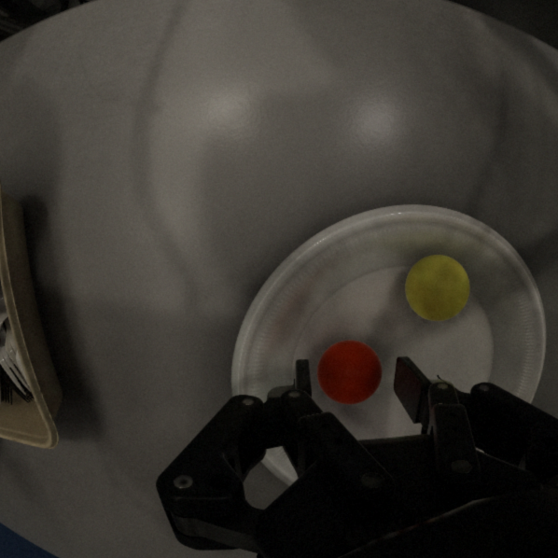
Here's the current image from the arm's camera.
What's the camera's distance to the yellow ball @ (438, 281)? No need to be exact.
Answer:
15 centimetres
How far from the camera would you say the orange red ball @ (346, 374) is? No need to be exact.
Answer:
16 centimetres
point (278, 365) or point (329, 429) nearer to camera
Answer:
point (329, 429)
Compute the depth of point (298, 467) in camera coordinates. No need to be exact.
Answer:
10 centimetres
